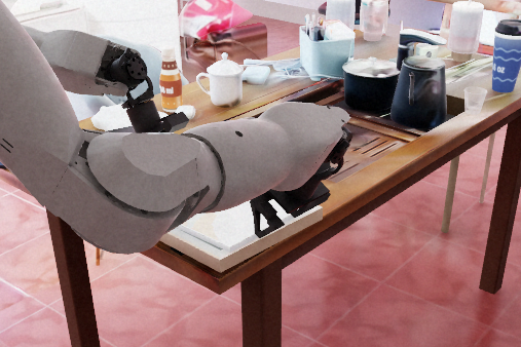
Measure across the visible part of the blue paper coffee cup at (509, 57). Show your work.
Actual span: about 19.6 cm
Opposite edges: (508, 92), (512, 19)
Span in the image = sqrt((512 - 508)^2 + (92 - 19)^2) = 73 px
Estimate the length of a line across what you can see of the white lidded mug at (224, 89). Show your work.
Actual span: about 10.4 cm
Opposite edges: (203, 90), (241, 89)
Span in the image = sqrt((241 - 203)^2 + (90 - 89)^2) = 38 px
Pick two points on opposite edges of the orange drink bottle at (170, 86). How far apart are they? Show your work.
Actual span: about 13.7 cm
Opposite edges: (169, 58), (172, 111)
Span in the image = sqrt((172 - 169)^2 + (111 - 58)^2) = 53 px
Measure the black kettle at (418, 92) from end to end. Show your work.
Actual span: about 15.5 cm
Opposite edges: (417, 128), (420, 68)
Span in the image = sqrt((420 - 417)^2 + (128 - 68)^2) = 60 px
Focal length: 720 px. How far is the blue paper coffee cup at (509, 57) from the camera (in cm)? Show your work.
Depth = focal length * actual span / span in the image = 720 * 19.6 / 73 = 193.3 cm
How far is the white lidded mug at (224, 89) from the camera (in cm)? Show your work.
Depth = focal length * actual span / span in the image = 720 * 10.4 / 38 = 197.1 cm
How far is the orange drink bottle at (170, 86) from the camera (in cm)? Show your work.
Depth = focal length * actual span / span in the image = 720 * 13.7 / 53 = 186.1 cm
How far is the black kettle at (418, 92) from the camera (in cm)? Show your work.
Depth = focal length * actual span / span in the image = 720 * 15.5 / 60 = 186.0 cm
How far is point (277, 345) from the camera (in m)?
1.45
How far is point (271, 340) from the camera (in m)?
1.43
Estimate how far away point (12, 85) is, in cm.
68.4
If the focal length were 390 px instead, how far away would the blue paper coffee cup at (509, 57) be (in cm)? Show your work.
Depth = focal length * actual span / span in the image = 390 * 19.6 / 73 = 104.7 cm
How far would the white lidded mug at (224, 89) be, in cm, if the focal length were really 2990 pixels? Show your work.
Depth = focal length * actual span / span in the image = 2990 * 10.4 / 38 = 818.3 cm
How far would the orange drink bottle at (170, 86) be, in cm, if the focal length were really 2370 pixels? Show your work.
Depth = focal length * actual span / span in the image = 2370 * 13.7 / 53 = 612.6 cm
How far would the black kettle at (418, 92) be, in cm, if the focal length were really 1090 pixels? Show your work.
Depth = focal length * actual span / span in the image = 1090 * 15.5 / 60 = 281.6 cm
